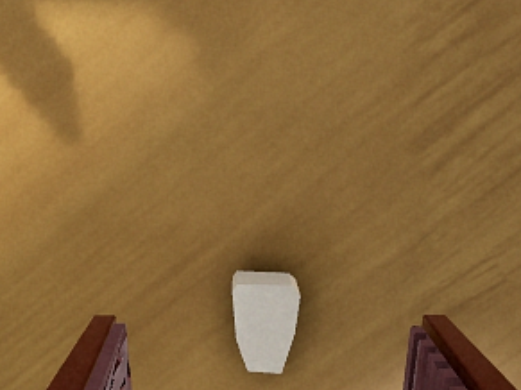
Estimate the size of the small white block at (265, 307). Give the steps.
Physical size: about 3.3 cm
Edges: (263, 372), (267, 271)
Size in the image = sqrt((267 - 263)^2 + (372 - 271)^2) = 101 px
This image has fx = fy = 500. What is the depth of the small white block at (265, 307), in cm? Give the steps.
Distance from the camera = focal length * physical size / size in the image = 500 * 3.3 / 101 = 16.3 cm
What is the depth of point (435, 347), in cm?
7.9
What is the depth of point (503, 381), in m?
0.068
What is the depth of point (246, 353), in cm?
16.0
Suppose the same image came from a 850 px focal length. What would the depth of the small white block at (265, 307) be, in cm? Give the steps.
Distance from the camera = focal length * physical size / size in the image = 850 * 3.3 / 101 = 27.8 cm
